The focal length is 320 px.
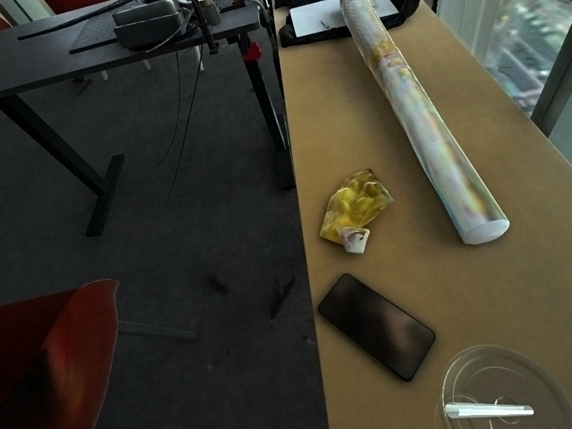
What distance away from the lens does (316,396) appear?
1.069m

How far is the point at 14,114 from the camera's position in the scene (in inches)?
55.04

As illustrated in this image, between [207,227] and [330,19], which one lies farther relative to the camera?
[207,227]

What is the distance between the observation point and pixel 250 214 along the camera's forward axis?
1567 mm

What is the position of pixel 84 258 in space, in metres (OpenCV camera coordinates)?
(-0.976, 0.212, 1.660)

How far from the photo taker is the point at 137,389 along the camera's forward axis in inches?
48.46

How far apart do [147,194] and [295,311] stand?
43.01 inches

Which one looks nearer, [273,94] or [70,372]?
[70,372]

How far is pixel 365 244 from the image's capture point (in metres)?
0.485

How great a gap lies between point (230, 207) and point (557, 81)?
134.2 centimetres

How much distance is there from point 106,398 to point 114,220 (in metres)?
0.858

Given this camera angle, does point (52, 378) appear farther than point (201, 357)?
No

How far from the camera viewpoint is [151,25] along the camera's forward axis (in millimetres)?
934

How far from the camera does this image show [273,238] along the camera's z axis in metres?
1.458

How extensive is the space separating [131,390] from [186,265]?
19.35 inches

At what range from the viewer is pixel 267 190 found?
1628mm

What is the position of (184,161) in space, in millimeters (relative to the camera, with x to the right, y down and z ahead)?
(-584, -315, 1916)

